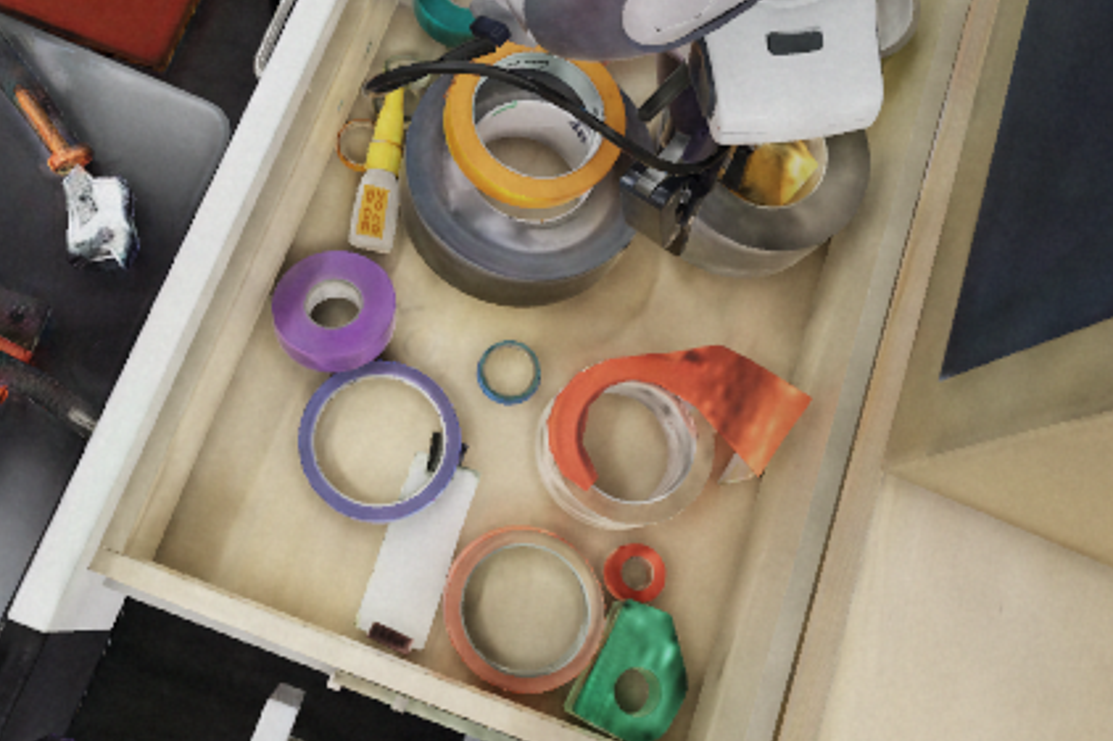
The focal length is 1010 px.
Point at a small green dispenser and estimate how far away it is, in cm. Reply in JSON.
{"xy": [626, 623], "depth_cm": 55.8}
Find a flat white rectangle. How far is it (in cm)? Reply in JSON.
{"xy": [433, 531], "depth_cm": 58.4}
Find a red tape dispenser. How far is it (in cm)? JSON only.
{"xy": [563, 460], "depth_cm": 54.8}
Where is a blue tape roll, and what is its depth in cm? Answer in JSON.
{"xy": [336, 386], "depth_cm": 58.6}
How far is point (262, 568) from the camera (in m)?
0.57
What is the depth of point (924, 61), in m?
0.61
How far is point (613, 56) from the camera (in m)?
0.34
